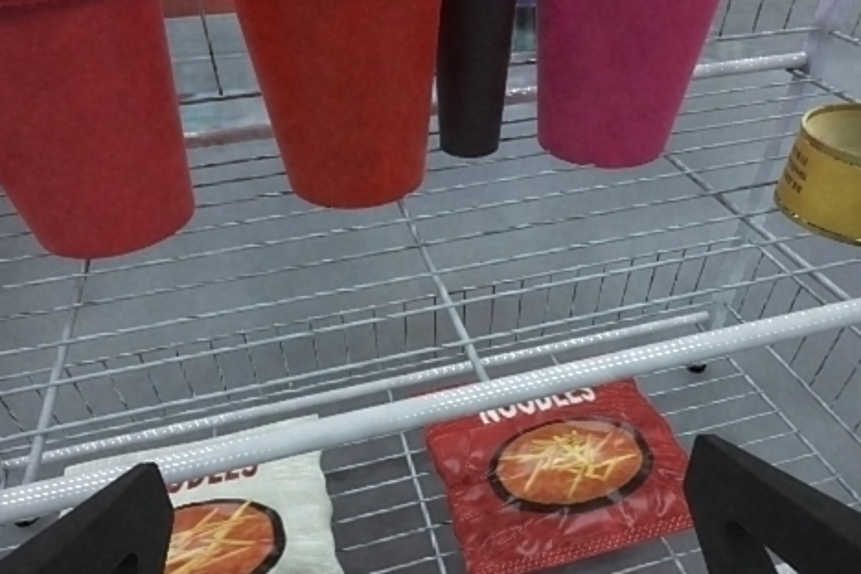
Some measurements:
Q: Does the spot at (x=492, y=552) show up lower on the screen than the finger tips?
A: yes
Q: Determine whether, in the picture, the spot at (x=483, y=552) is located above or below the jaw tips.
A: below
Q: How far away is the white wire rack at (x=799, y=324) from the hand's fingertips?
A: 18.9 cm
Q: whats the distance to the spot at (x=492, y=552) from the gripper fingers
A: 33.7 cm
